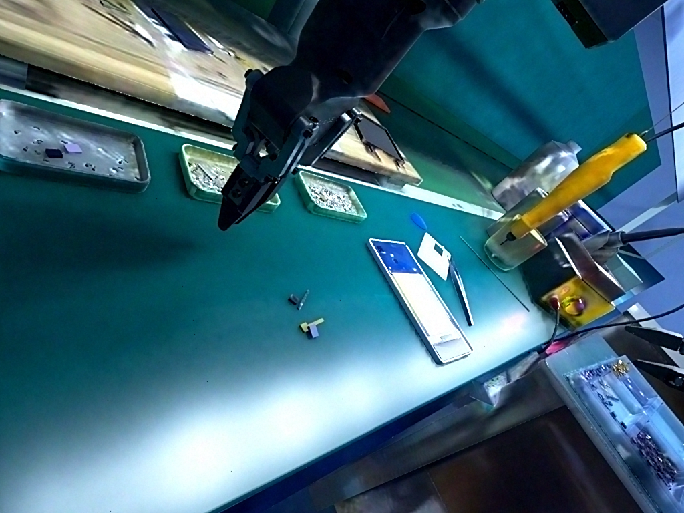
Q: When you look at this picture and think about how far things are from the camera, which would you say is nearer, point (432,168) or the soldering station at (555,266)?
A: soldering station at (555,266)
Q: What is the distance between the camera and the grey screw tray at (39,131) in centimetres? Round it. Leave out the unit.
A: 25
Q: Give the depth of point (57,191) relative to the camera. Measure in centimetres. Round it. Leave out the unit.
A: 24
